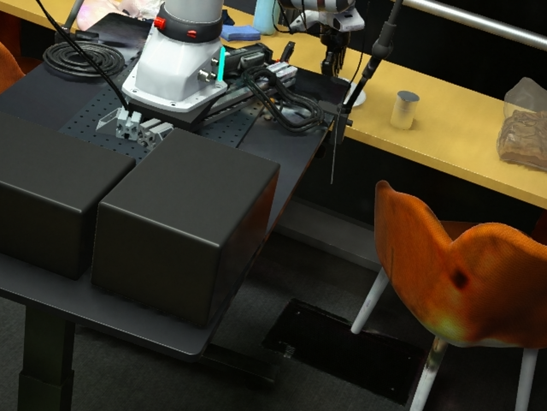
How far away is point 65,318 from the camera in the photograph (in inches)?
54.16

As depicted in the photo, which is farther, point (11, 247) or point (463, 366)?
point (463, 366)

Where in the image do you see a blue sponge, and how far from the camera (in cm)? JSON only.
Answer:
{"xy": [234, 31], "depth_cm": 263.7}

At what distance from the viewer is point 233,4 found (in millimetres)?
2885

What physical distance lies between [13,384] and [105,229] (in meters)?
1.245

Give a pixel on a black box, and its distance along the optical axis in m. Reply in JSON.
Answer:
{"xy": [208, 209], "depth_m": 1.372}

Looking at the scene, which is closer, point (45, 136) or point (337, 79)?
point (45, 136)

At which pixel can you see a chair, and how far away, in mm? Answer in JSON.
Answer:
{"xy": [502, 271], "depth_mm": 2038}

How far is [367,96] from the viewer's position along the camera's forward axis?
2506 millimetres

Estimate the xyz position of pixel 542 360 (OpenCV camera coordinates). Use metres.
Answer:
(0.832, 0.478, 2.917)

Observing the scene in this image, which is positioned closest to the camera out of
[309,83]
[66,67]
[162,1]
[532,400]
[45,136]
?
[45,136]

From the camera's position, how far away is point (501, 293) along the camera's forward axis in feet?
6.887

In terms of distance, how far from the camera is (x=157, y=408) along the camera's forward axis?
2463mm

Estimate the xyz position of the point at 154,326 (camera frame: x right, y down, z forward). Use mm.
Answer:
(-173, 176, 1375)

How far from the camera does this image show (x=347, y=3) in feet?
7.181

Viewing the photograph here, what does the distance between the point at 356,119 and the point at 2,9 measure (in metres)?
1.018

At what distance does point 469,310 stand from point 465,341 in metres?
0.137

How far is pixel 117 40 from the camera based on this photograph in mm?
2126

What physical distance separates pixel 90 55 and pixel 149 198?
720 mm

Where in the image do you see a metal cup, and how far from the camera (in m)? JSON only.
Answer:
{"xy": [400, 116], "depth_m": 2.359}

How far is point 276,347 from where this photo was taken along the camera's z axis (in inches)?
107.87
